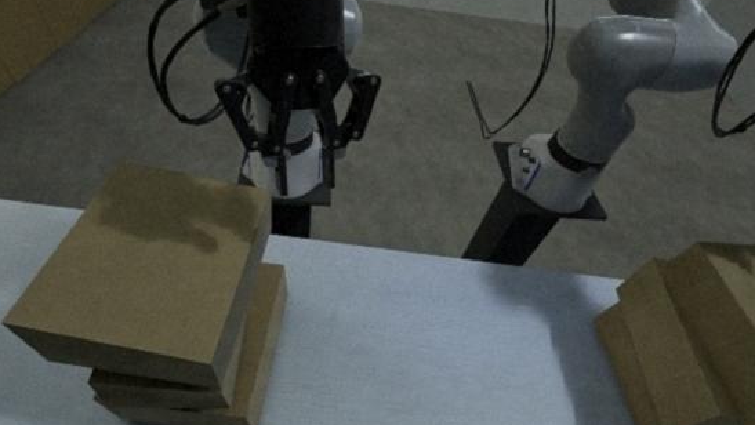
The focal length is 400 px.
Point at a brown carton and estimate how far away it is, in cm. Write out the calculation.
Pixel: (204, 247)
Edge pixels: (117, 372), (156, 168)
Apparent size = √((156 - 117)² + (372 - 168)²) = 208 px
True size ≈ 23.5 cm
Depth = focal length · true size / apparent size = 400 · 23.5 / 208 = 45.2 cm
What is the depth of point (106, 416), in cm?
56.0
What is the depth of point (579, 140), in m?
0.761
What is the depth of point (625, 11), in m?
0.701
